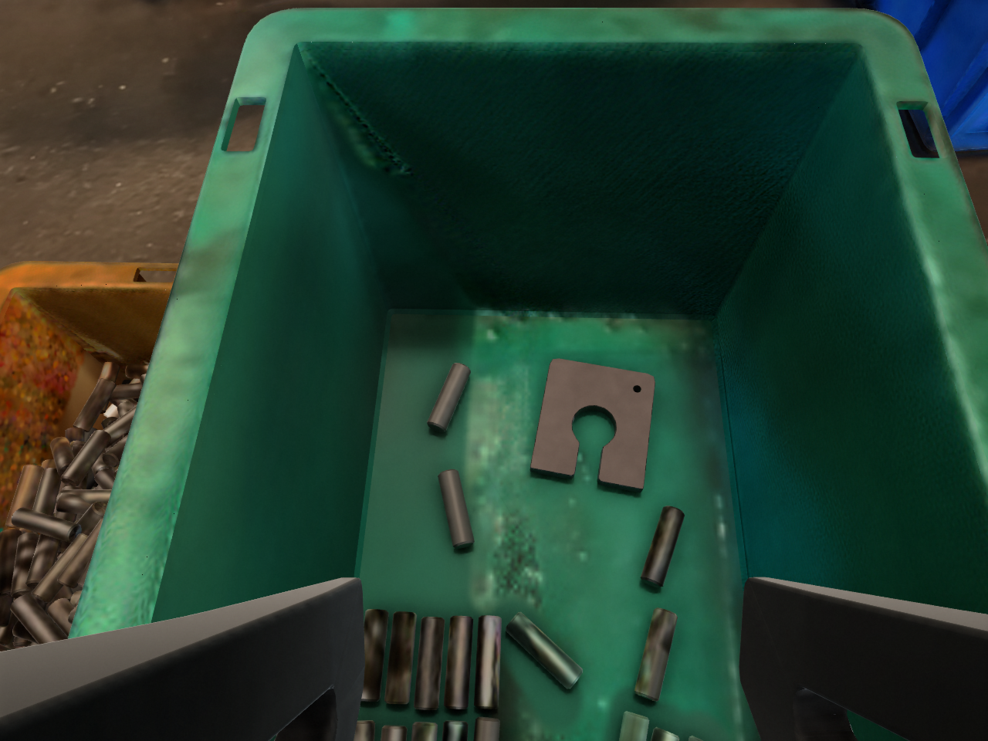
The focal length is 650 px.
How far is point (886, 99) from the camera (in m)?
0.186
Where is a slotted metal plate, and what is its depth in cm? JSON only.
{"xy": [621, 472], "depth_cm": 28.5}
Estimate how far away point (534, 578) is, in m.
0.274
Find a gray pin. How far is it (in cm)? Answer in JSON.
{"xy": [458, 532], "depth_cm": 27.3}
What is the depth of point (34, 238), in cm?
58.3
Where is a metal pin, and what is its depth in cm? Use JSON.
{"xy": [28, 517], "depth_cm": 32.4}
